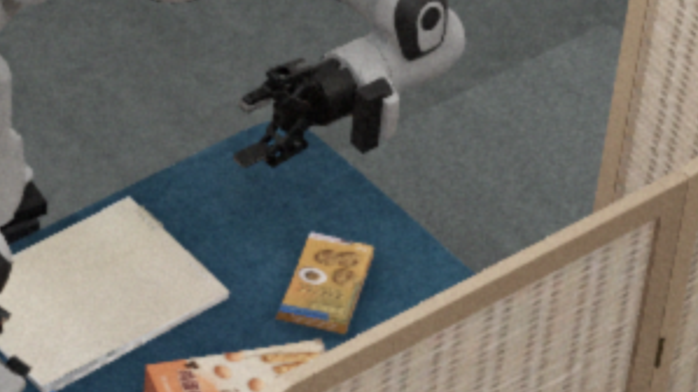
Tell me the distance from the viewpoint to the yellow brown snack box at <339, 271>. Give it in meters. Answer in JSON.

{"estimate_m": 4.59}

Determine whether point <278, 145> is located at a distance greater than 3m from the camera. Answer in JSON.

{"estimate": true}

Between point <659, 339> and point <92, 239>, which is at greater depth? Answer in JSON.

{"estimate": "point <92, 239>"}

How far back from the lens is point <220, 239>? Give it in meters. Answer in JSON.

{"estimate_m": 4.65}

